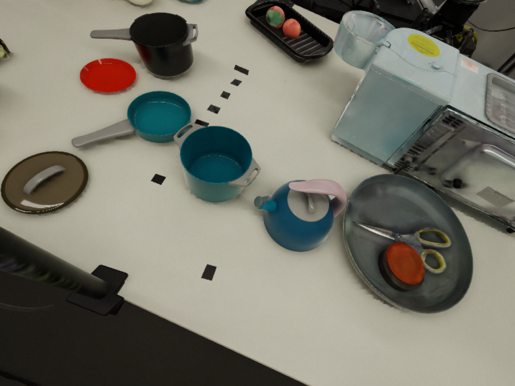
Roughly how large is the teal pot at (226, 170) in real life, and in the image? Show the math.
Real span ~ 13.6 cm
Opposite edges: (199, 124), (233, 197)
Apparent span = sqrt((233 - 199)**2 + (197 - 124)**2) = 81 px
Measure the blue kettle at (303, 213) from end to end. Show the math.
Real span ~ 14.7 cm
Opposite edges: (267, 231), (346, 193)
Apparent span = sqrt((346 - 267)**2 + (231 - 193)**2) = 88 px
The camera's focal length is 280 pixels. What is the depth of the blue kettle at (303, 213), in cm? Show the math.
Depth = focal length * real span / apparent span = 280 * 14.7 / 88 = 46.8 cm
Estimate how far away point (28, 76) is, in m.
0.537
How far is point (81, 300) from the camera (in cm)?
36.9
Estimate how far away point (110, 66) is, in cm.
59.1
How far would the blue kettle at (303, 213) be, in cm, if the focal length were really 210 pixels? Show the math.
Depth = focal length * real span / apparent span = 210 * 14.7 / 88 = 35.1 cm
